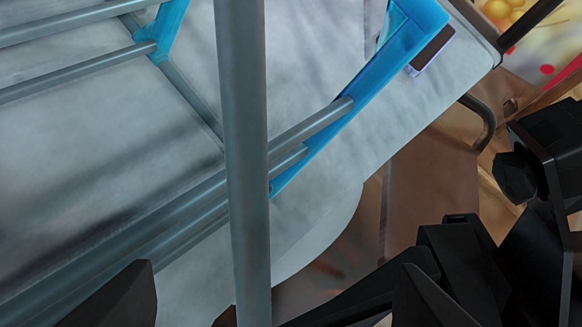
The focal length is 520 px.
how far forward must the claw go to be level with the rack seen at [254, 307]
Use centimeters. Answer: It's 4.4cm.
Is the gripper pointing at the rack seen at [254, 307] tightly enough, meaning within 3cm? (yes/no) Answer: No.
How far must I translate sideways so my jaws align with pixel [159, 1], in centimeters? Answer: My estimate is 10.9cm left.
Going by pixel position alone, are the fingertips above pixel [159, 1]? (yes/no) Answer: No.
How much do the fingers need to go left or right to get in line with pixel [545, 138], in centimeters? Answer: Around 8.0cm right.
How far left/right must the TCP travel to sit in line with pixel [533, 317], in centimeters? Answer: 8.8cm right.
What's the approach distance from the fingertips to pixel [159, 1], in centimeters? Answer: Still 37.2cm.
